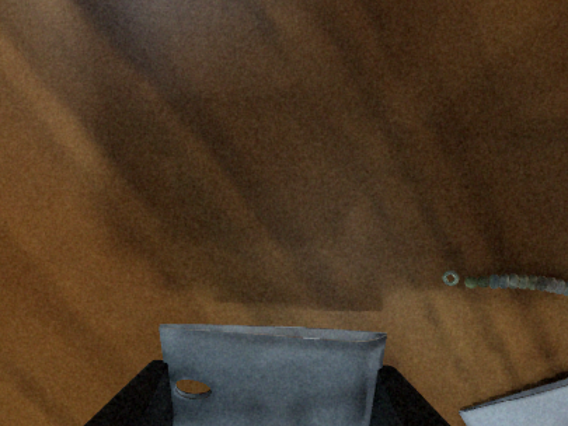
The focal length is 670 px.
Question: Range to the point at x=361, y=376? Reply in plain English.
Answer: Seen from the camera, the point at x=361, y=376 lies at a depth of 10.7 cm.

Question: Tell me the distance from the viewpoint to the point at x=153, y=393. Reply in plain English.
Answer: The point at x=153, y=393 lies at roughly 9.6 cm from the camera.

Question: Quick one: depth of the point at x=354, y=351? Reply in plain English.
Answer: Measured from the camera, the point at x=354, y=351 is 10.4 cm away.

Question: how far apart the point at x=330, y=342 and the point at x=361, y=376
Reply in plain English.
Answer: The actual distance between the point at x=330, y=342 and the point at x=361, y=376 is close to 0.9 cm.

Question: Length of the straight line joining the point at x=153, y=393 and the point at x=157, y=388? Reply in plain English.
Answer: The straight-line distance between the point at x=153, y=393 and the point at x=157, y=388 is 0.3 cm.

Question: how far the point at x=166, y=421 from the point at x=174, y=393
Reply in plain English.
Answer: From the point at x=166, y=421 to the point at x=174, y=393 it is 0.5 cm.

Question: Depth reading at the point at x=166, y=421? Reply in plain English.
Answer: The estimated depth of the point at x=166, y=421 from the camera is 10.9 cm.

